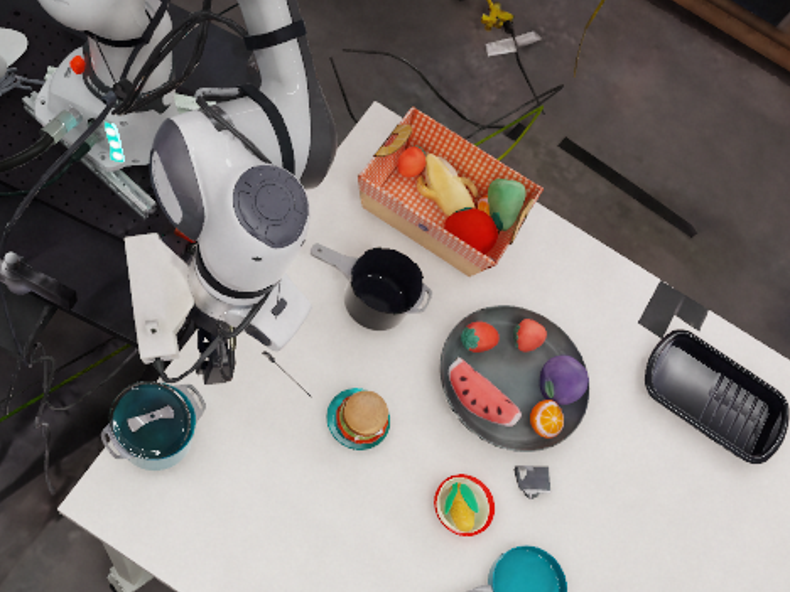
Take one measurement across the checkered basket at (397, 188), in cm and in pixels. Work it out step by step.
Actual size ≈ 26.2 cm
Endpoints: (378, 149), (514, 238)
Size in pixels = √((514 - 378)² + (238 - 149)²) = 163 px
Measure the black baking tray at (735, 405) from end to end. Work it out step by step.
Actual size ≈ 25.5 cm
Endpoints: (651, 352), (783, 440)
Size in pixels = √((783 - 651)² + (440 - 352)²) = 159 px
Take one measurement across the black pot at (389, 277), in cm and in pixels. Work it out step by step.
Actual size ≈ 11.3 cm
Endpoints: (344, 293), (404, 254)
Size in pixels = √((404 - 344)² + (293 - 254)²) = 72 px
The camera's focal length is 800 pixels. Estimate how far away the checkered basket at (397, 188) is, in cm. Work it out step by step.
Depth = focal length · actual size / size in pixels = 800 · 26.2 / 163 = 128.6 cm
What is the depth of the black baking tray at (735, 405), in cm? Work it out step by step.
Depth = focal length · actual size / size in pixels = 800 · 25.5 / 159 = 128.3 cm
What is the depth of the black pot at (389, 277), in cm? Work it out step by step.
Depth = focal length · actual size / size in pixels = 800 · 11.3 / 72 = 125.6 cm
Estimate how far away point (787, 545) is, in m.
1.283
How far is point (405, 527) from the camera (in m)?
1.192
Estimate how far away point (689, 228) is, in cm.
243.0
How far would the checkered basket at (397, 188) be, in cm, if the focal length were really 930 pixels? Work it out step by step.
Depth = focal length · actual size / size in pixels = 930 · 26.2 / 163 = 149.5 cm
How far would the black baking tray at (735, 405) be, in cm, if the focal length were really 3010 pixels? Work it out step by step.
Depth = focal length · actual size / size in pixels = 3010 · 25.5 / 159 = 482.7 cm
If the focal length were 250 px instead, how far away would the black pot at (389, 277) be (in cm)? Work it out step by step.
Depth = focal length · actual size / size in pixels = 250 · 11.3 / 72 = 39.2 cm
